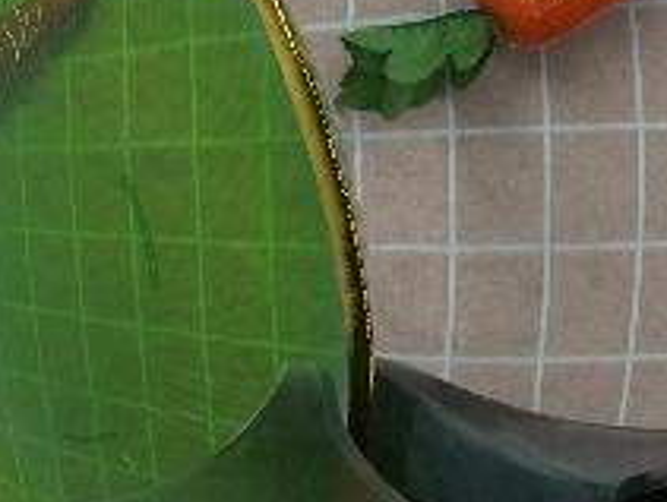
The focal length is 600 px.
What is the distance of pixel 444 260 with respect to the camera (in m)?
0.25

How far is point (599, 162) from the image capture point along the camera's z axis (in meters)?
0.22

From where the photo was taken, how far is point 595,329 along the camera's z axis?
23.4 cm

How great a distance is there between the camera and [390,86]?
201 mm

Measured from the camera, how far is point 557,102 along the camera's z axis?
0.22 m

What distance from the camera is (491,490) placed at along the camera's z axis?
48mm

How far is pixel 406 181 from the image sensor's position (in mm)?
245

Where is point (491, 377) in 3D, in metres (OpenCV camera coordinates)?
(0.068, 0.055, 0.247)

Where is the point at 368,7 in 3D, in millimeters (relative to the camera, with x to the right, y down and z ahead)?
(16, -100, 234)

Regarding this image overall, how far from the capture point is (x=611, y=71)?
0.21 metres

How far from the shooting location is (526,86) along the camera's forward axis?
224mm

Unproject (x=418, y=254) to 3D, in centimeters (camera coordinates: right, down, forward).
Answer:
(3.6, 0.2, 24.9)
